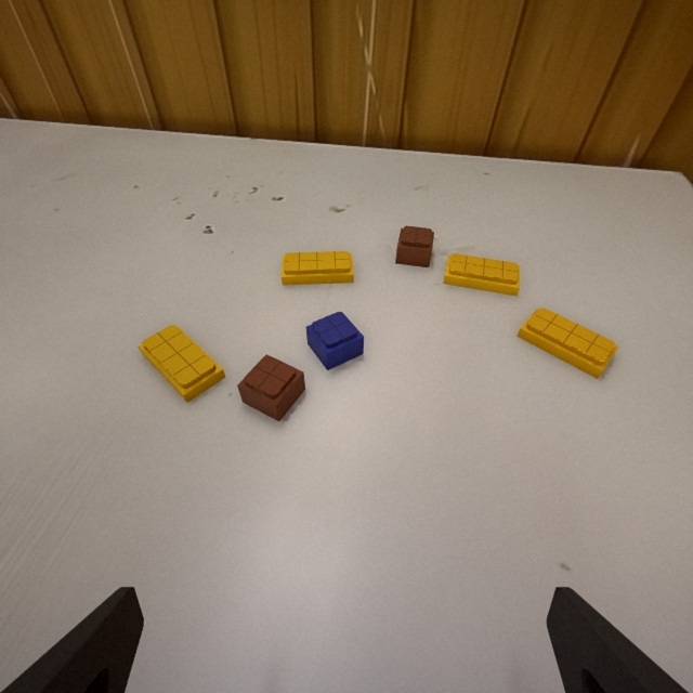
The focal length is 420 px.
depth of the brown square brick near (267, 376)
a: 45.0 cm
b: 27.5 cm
b
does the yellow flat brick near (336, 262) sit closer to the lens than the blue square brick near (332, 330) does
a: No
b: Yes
a
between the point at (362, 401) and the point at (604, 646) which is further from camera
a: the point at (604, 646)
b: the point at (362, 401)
b
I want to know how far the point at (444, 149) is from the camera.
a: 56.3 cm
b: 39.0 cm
a
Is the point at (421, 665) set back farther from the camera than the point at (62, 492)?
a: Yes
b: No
b
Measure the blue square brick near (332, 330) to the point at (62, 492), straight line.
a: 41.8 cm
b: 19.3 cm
b
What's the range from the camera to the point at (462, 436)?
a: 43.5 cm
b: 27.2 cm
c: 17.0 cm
b
